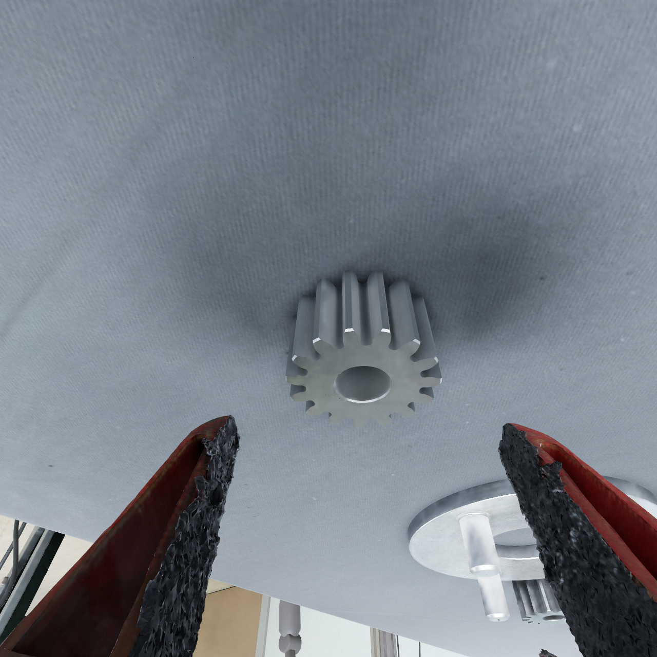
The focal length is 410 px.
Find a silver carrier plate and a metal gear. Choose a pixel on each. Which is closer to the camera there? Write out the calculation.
Silver carrier plate: at (438, 534), depth ≈ 22.6 cm
Metal gear: at (346, 364), depth ≈ 10.5 cm
Depths: 10.5 < 22.6
Closer: metal gear
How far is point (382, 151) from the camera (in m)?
0.093
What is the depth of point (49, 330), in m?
0.134
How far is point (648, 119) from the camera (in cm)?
8.7
